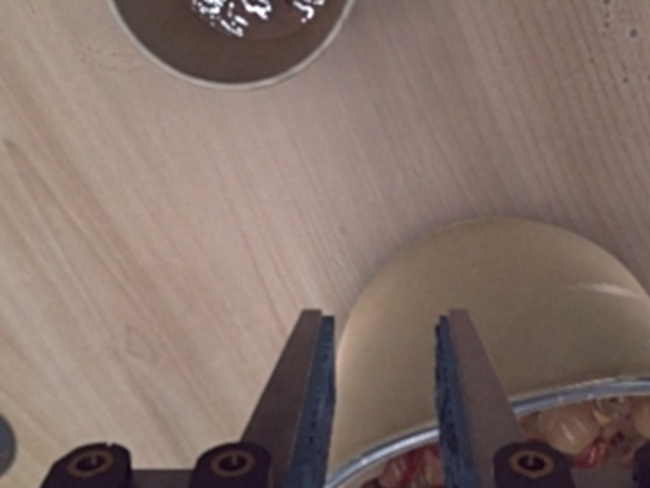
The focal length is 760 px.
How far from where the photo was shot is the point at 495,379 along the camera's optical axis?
14.3 cm

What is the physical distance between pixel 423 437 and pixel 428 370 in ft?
0.101

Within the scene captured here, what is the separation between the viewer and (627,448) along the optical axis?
8.50 inches

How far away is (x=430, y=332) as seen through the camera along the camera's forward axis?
0.809 ft

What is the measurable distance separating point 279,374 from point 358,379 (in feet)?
0.344

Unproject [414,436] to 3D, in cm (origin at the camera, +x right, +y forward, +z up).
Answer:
(2.4, 20.1, -5.0)

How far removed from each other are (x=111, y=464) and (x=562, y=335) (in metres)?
0.146

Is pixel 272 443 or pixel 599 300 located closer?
pixel 272 443

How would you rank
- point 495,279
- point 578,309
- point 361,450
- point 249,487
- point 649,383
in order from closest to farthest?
point 249,487 < point 649,383 < point 361,450 < point 578,309 < point 495,279

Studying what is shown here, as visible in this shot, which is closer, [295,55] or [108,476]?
[108,476]

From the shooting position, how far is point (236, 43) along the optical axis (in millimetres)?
249

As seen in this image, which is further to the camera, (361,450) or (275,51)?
(275,51)

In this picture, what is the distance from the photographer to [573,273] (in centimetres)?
26.0

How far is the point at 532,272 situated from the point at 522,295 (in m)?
0.017

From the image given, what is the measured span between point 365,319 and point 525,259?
65 millimetres

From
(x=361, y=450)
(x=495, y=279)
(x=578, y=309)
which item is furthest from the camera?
(x=495, y=279)

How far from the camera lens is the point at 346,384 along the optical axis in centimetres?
25.7

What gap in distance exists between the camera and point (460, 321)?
169 millimetres

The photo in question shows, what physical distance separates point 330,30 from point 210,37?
55mm

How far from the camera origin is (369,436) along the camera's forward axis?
21.5 cm

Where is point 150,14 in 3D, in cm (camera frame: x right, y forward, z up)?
(-5.1, 22.4, 6.7)

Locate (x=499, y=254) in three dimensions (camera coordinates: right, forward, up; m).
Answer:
(0.065, 0.278, -0.004)

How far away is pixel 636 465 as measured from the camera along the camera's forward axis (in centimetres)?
10.7
